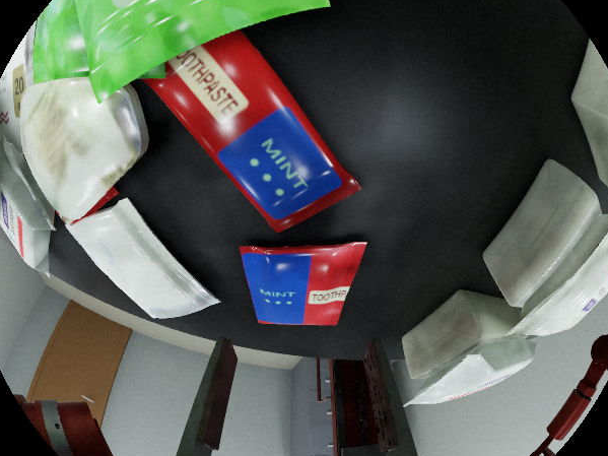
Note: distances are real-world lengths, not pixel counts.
From the spot at pixel (231, 295) to the spot at pixel (186, 287) it is 34 mm.
The range from the camera to the toothpaste packet at (301, 280) is 133 mm.
The z-distance from the camera to the long white packet at (150, 272) is 130 mm.
Of the spot at pixel (231, 295) and the spot at pixel (296, 345), the one nearer the lens is the spot at pixel (231, 295).
From the viewpoint of this photo, the white rectangular block at (452, 322) is 152 mm away.
Out of the spot at pixel (186, 287) and the spot at pixel (202, 385), closest to the camera is the spot at pixel (202, 385).
Seen from the camera, the spot at pixel (386, 385) lies at a depth of 78 mm.
The spot at pixel (203, 164) is at a depth of 98 mm.
